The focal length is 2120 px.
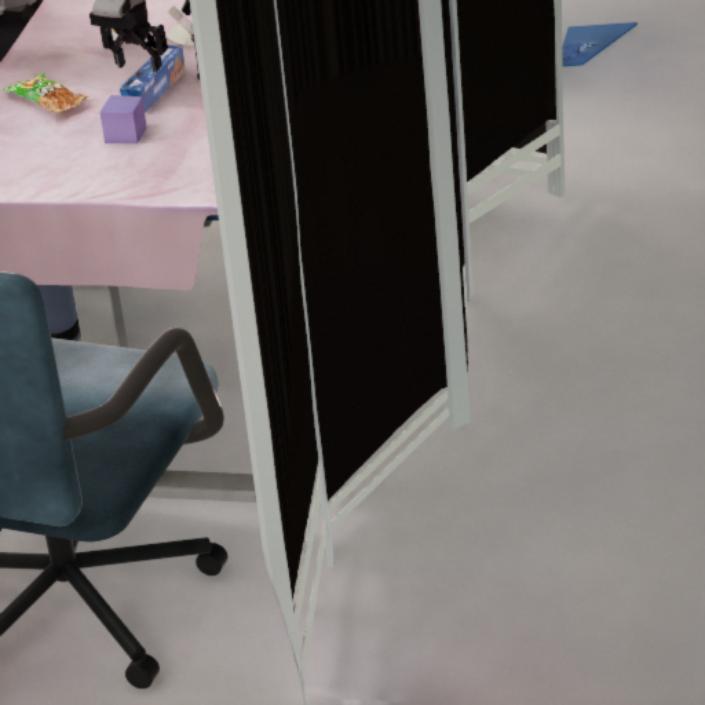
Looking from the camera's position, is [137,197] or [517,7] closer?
[137,197]

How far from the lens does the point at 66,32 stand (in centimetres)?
474.5

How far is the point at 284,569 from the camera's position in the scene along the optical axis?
12.128 feet

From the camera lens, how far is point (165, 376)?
13.324 feet

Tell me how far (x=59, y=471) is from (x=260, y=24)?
0.825 m

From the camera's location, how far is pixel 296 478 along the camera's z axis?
12.538ft

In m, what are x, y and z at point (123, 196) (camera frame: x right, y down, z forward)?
(-0.442, -0.301, 4.088)

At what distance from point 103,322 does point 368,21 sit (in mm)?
833

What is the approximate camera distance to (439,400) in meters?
4.539

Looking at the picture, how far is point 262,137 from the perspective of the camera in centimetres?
347.6

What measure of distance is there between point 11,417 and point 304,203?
0.710 meters

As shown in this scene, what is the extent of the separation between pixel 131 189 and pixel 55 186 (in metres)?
0.156

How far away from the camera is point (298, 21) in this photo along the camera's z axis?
147.05 inches

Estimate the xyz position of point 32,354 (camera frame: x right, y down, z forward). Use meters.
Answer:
(-0.523, 0.003, 3.460)

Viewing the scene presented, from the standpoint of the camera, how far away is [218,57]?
124.21 inches

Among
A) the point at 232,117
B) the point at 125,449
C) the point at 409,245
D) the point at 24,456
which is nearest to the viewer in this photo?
the point at 232,117

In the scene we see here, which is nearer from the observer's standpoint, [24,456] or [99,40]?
[24,456]

